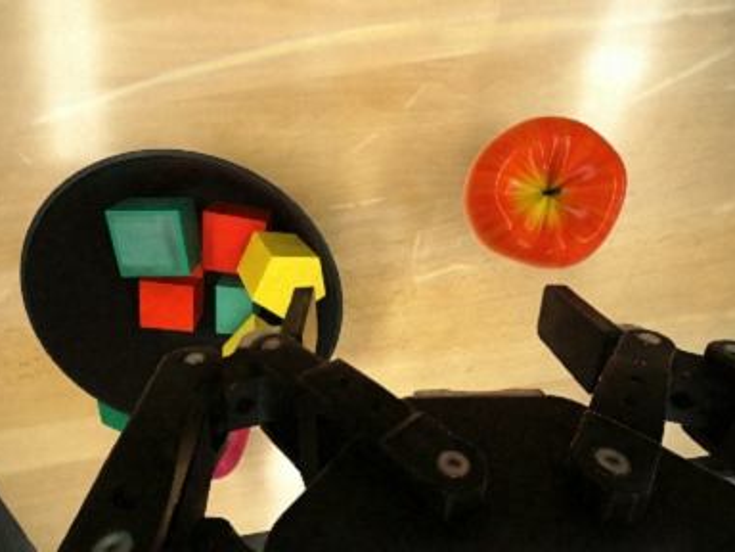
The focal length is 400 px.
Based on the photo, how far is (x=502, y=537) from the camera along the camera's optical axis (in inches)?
2.38

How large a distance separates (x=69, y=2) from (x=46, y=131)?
0.072 m

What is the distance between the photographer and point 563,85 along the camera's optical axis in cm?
25.5

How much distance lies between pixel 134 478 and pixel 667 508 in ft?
0.284

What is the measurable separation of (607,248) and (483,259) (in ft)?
0.306

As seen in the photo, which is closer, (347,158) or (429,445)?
(429,445)

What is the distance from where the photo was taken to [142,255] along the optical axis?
0.716 ft

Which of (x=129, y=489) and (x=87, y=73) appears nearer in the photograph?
(x=129, y=489)

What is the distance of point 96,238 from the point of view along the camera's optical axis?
0.791 feet

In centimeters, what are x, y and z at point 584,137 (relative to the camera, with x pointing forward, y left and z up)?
(19.5, -10.3, 6.6)

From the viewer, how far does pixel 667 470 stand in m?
0.073

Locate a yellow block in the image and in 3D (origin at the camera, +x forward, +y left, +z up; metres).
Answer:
[276, 261], at (0.205, 0.047, 0.008)

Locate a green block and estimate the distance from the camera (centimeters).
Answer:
(148, 252), 21.8 centimeters

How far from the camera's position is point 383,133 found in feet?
0.838

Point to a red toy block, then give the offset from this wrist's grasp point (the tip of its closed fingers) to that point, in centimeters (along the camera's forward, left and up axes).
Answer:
(165, 305), offset (8.6, 15.0, -1.0)

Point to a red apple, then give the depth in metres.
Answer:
[517, 209], 0.201 metres

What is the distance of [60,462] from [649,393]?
0.422 m

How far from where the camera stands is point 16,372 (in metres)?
0.295

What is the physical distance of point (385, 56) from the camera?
239 millimetres

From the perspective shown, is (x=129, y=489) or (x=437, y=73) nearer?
(x=129, y=489)

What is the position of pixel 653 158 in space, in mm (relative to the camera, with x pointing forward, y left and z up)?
(279, -194, 80)
